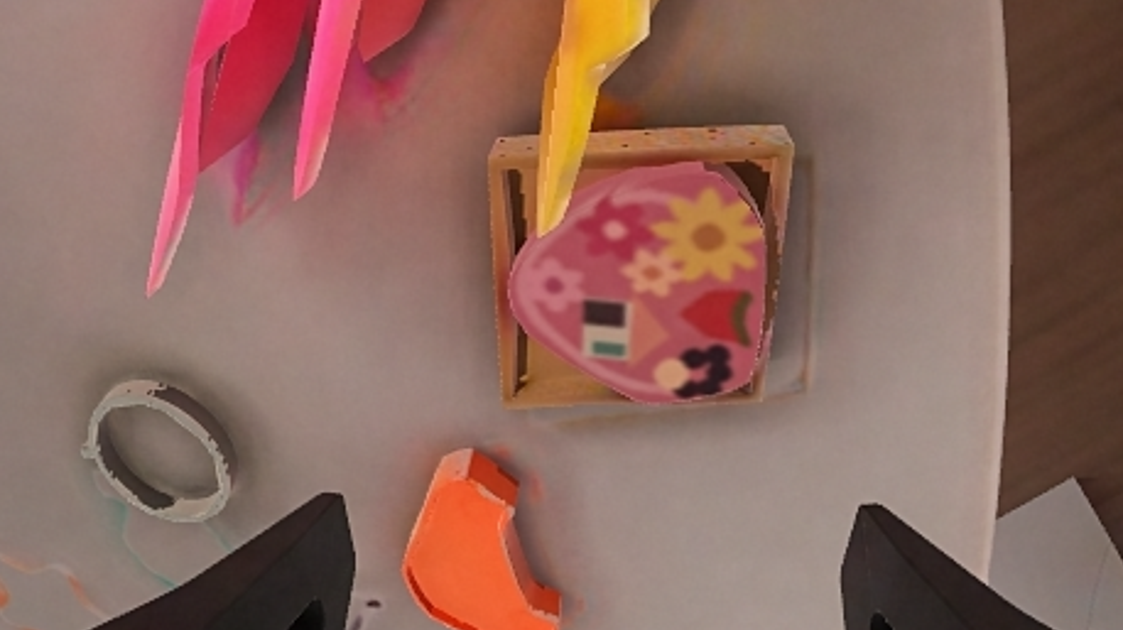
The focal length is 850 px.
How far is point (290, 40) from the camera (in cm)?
14.7
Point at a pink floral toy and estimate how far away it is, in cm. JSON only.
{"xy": [677, 322], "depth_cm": 15.9}
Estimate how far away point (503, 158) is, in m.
0.149
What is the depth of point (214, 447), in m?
0.189
